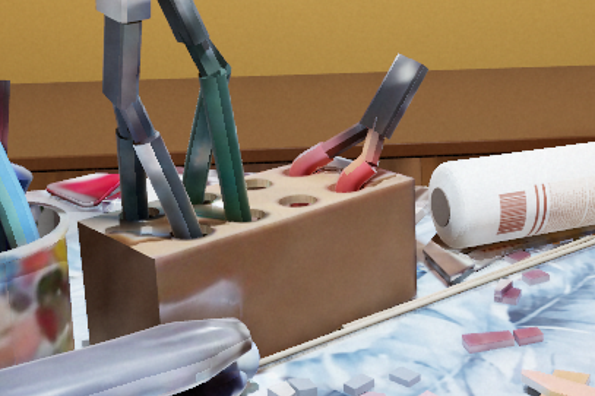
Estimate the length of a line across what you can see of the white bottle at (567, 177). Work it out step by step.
Physical size: about 5.9 cm
Edges: (563, 146), (574, 227)
Apparent size = sqrt((574 - 563)^2 + (227 - 146)^2) = 82 px
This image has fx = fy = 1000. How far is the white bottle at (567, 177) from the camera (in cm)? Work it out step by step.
Distance from the camera = focal length * physical size / apparent size = 1000 * 5.9 / 82 = 72.0 cm
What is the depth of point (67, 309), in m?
0.52
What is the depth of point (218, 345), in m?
0.47
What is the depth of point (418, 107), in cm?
152.2
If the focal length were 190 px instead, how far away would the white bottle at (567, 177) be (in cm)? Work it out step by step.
Distance from the camera = focal length * physical size / apparent size = 190 * 5.9 / 82 = 13.7 cm
